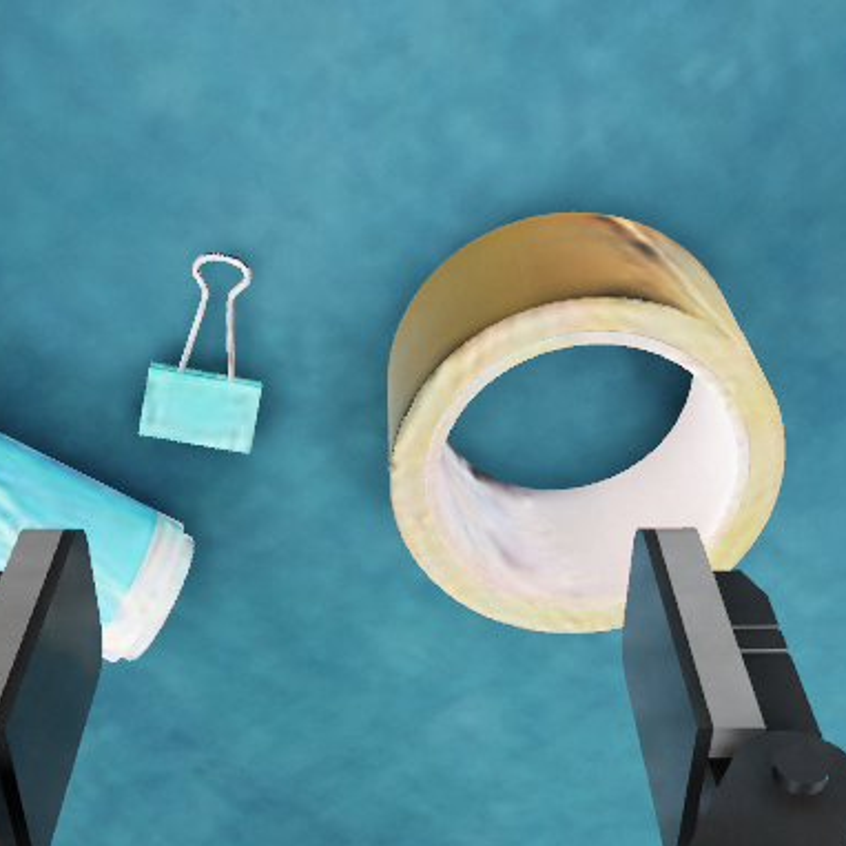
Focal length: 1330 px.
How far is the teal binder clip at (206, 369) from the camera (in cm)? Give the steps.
Real span ≈ 5.4 cm
Edge pixels: (194, 442), (225, 255)
Apparent span = √((225 − 194)² + (442 − 255)²) = 190 px
Depth = focal length × real span / apparent span = 1330 × 5.4 / 190 = 37.8 cm
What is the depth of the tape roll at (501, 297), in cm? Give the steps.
Real span ≈ 9.7 cm
Edge pixels: (394, 512), (741, 332)
Apparent span = √((741 − 394)² + (512 − 332)²) = 391 px
Depth = focal length × real span / apparent span = 1330 × 9.7 / 391 = 33.0 cm
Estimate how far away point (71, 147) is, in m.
0.347
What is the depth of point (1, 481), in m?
0.365
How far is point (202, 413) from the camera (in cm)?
38.0
